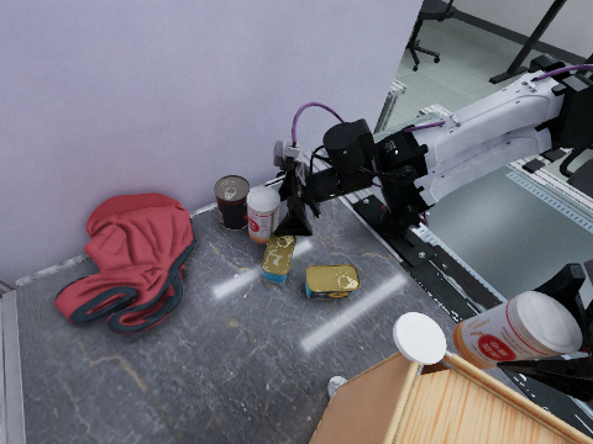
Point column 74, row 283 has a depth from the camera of 484 mm.
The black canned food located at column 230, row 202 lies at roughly 553 mm from the camera.
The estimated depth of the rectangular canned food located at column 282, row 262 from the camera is 540 mm.
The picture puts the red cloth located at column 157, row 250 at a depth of 541 mm.
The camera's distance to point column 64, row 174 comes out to 460 mm.
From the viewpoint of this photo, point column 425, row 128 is 465 mm away.
